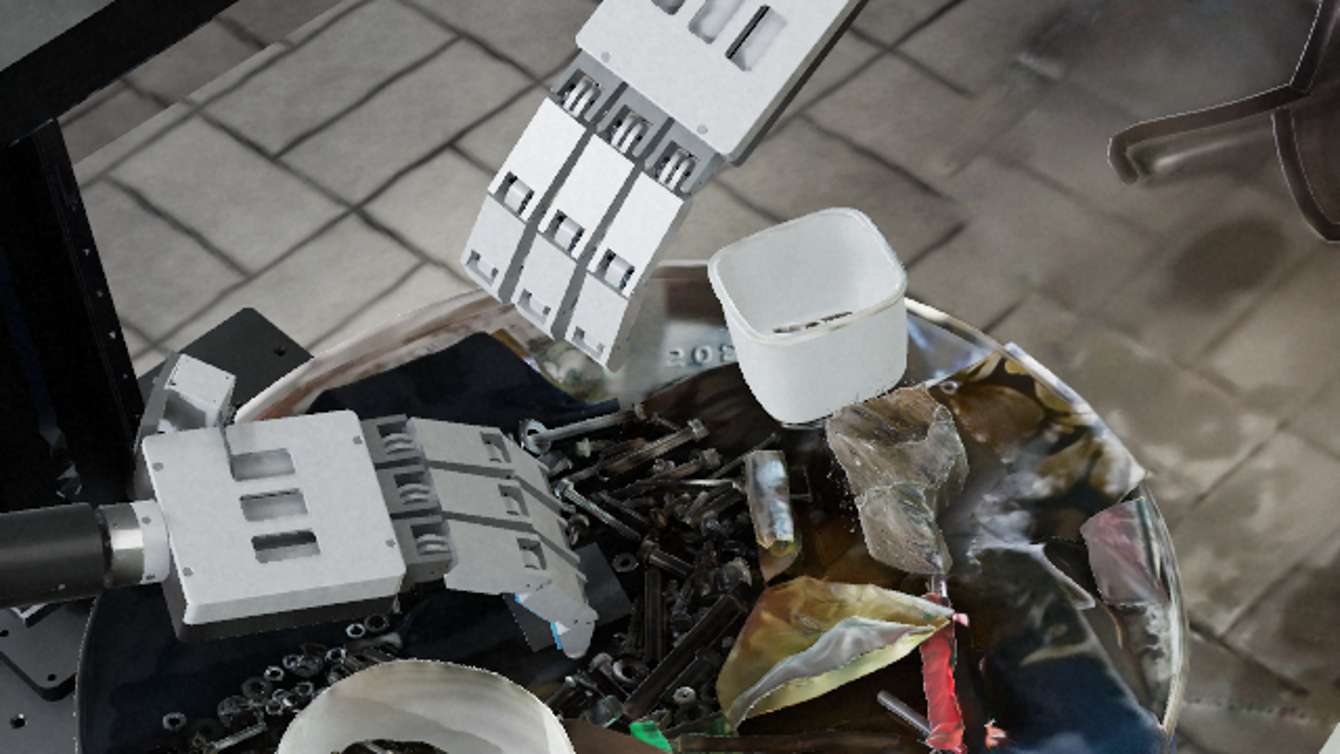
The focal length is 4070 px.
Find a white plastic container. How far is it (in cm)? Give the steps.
Pixel: (802, 375)
Opposite edges: (733, 344), (906, 283)
Apparent size = sqrt((906 - 733)^2 + (344 - 283)^2) = 183 px
Real size ≈ 10.6 cm
Depth = focal length * real size / apparent size = 4070 * 10.6 / 183 = 235.7 cm
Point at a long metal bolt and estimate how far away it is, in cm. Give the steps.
Pixel: (545, 440)
Opposite edges: (519, 439), (640, 420)
Apparent size = sqrt((640 - 519)^2 + (439 - 420)^2) = 122 px
Real size ≈ 7.1 cm
Depth = focal length * real size / apparent size = 4070 * 7.1 / 122 = 236.9 cm
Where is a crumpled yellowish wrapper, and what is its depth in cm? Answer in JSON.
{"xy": [855, 625], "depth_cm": 210.8}
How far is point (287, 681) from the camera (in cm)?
217.1
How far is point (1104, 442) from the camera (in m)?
2.216
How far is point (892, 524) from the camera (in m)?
2.146
